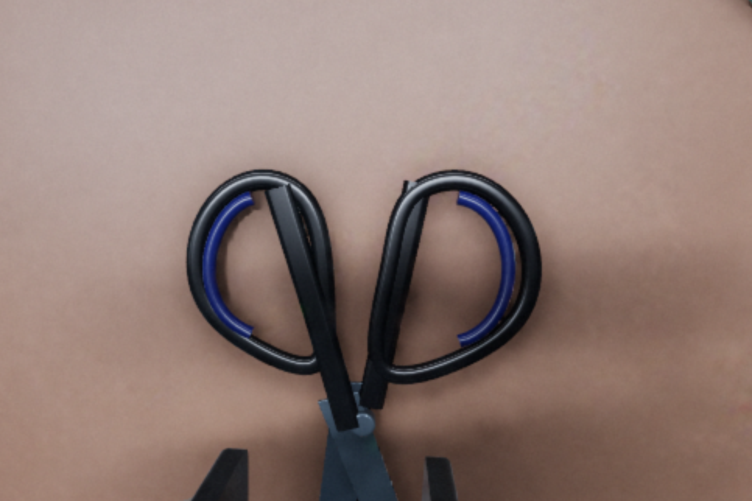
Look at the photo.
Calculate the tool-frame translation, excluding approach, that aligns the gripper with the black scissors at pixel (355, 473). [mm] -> right: 3, then down: 18
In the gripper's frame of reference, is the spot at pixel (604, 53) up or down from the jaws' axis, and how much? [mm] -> up: 112
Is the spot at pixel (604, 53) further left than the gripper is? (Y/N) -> N.
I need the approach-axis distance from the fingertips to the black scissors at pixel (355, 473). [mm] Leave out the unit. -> 44
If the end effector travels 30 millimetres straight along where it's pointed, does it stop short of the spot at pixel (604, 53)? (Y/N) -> Y.
